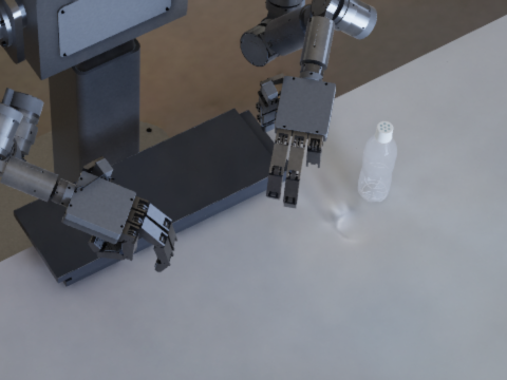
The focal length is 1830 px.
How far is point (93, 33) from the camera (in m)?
3.322
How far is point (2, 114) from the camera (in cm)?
310.7
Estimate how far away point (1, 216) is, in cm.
401.3
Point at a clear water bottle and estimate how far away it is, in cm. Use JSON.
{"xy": [373, 178], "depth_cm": 350.5}
